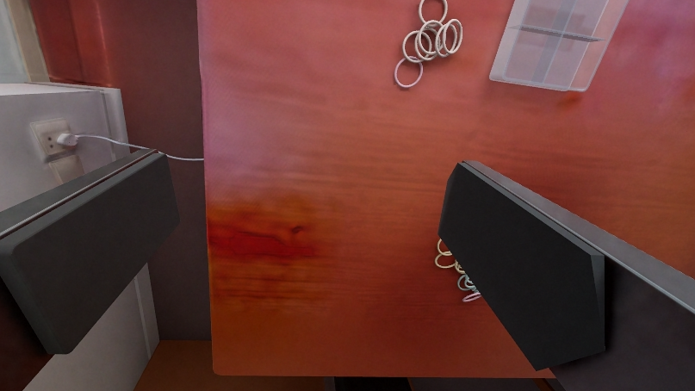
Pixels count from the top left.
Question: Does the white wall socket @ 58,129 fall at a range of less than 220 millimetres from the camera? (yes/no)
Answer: no

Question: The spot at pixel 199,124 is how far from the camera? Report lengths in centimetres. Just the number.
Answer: 80.0

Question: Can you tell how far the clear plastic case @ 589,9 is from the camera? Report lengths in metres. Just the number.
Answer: 0.192

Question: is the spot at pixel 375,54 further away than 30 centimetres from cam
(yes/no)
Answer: no

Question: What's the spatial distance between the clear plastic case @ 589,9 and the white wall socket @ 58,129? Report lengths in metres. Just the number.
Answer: 0.916

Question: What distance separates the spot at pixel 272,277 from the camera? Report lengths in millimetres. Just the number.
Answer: 238

